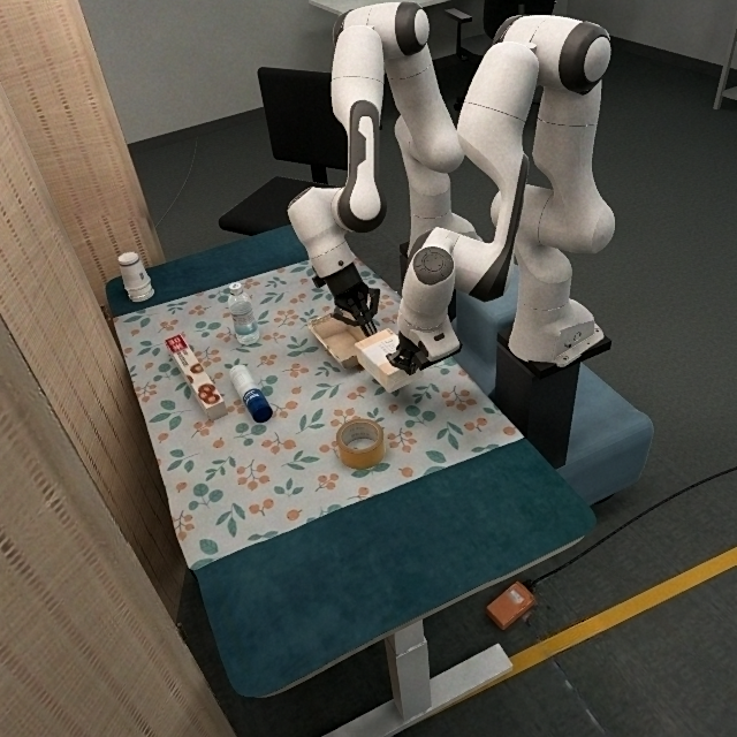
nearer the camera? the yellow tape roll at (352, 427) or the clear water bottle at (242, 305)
the yellow tape roll

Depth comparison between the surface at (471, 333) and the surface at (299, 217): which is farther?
the surface at (471, 333)

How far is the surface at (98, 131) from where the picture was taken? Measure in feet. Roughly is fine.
6 feet

